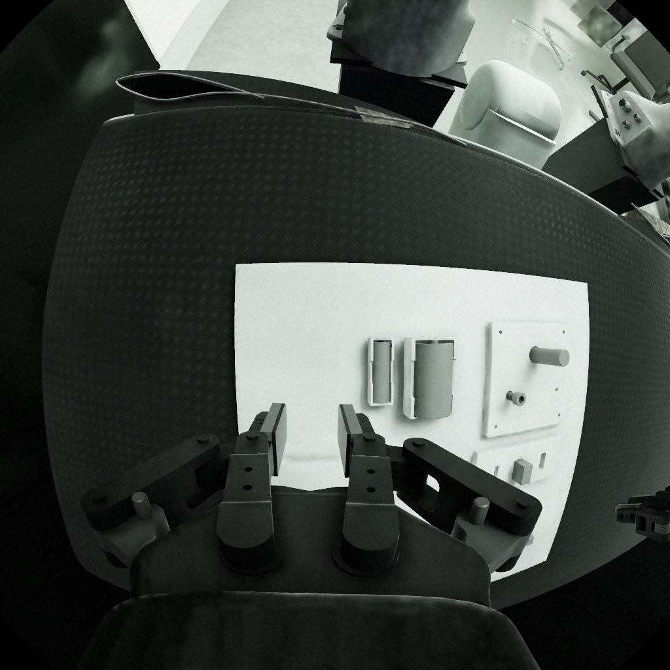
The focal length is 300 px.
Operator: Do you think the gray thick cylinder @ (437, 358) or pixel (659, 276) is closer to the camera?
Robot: the gray thick cylinder @ (437, 358)
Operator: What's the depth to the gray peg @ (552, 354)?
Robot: roughly 0.219 metres
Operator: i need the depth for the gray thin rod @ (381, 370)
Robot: roughly 0.234 metres
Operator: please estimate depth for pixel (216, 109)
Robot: roughly 0.242 metres
